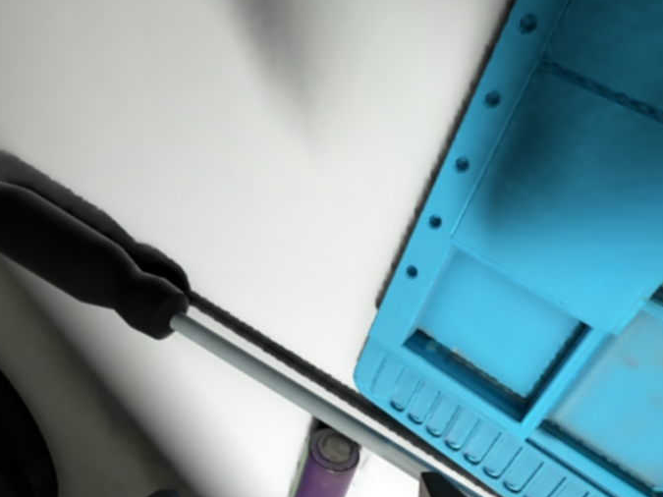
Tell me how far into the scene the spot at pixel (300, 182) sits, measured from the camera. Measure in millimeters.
164mm, roughly.
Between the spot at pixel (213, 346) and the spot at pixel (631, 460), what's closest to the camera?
The spot at pixel (631, 460) is closer to the camera.
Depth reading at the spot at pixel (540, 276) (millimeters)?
Its depth is about 122mm.
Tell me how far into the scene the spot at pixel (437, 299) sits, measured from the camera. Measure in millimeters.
About 149mm.
